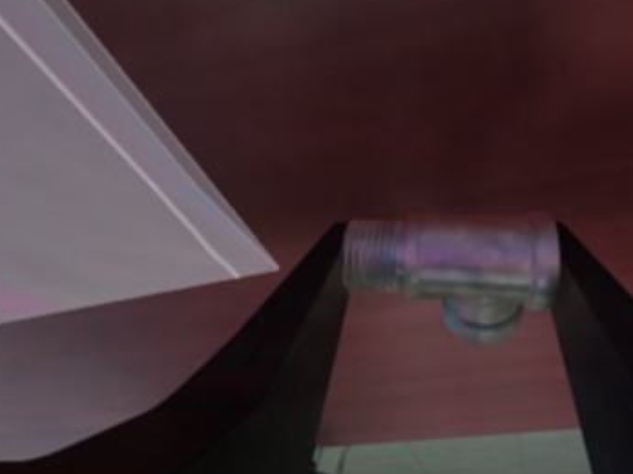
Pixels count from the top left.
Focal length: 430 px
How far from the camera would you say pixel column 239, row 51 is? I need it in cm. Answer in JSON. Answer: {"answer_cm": 12.2}
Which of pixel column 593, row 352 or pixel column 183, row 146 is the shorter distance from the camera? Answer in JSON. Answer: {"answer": "pixel column 593, row 352"}
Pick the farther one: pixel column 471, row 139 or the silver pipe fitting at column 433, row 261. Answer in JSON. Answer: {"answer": "pixel column 471, row 139"}
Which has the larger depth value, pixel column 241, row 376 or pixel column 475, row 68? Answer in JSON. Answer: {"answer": "pixel column 475, row 68"}
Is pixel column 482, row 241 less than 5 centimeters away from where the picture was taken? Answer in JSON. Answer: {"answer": false}
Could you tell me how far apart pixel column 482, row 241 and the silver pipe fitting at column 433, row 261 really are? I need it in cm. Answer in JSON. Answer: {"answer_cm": 1.3}
